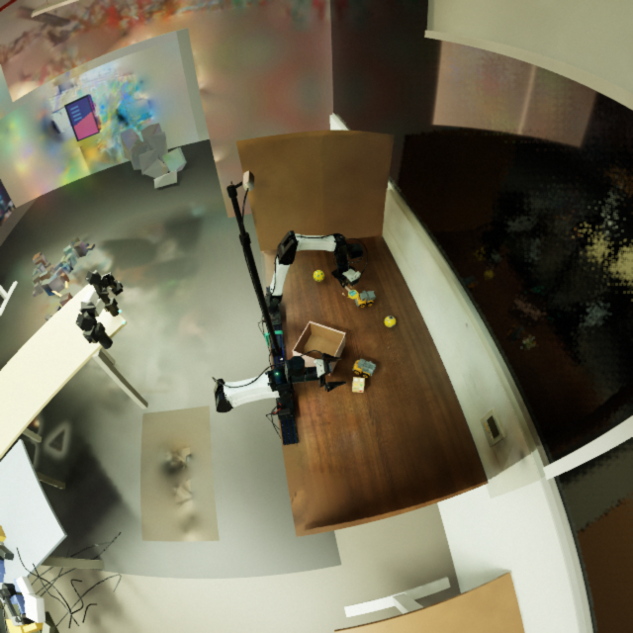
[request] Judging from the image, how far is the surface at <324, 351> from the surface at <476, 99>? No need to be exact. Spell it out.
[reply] one hundred twenty-six centimetres
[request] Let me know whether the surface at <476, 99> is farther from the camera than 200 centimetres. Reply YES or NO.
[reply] NO
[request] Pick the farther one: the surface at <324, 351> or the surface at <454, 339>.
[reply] the surface at <324, 351>
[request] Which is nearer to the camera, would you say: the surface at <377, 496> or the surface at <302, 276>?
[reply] the surface at <377, 496>
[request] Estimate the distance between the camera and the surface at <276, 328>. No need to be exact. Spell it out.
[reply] one hundred sixty-one centimetres
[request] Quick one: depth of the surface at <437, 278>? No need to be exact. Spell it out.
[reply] one hundred thirty-nine centimetres
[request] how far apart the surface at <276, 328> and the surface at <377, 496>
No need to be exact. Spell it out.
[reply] ninety-three centimetres
